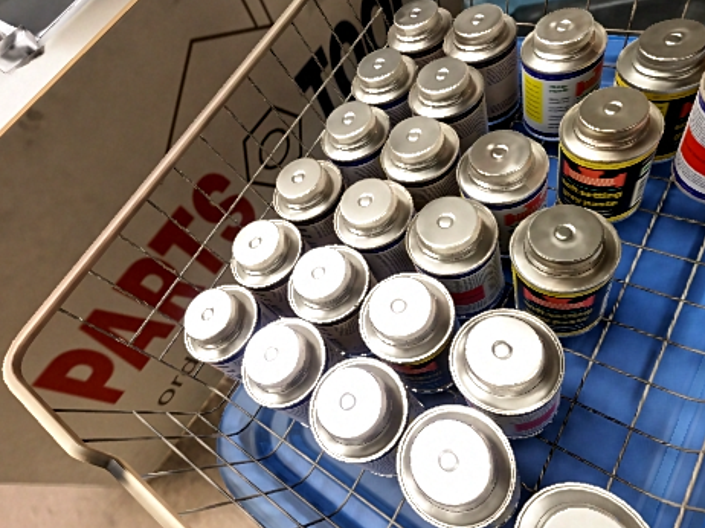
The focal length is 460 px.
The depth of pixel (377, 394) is 0.28 metres.
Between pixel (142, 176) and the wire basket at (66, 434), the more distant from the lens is pixel (142, 176).
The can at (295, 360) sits 0.31 metres from the camera.
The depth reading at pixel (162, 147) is 0.84 metres.
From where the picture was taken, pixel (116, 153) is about 0.78 metres away.
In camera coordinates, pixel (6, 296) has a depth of 0.74 metres.
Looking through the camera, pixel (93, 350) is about 0.92 metres away.
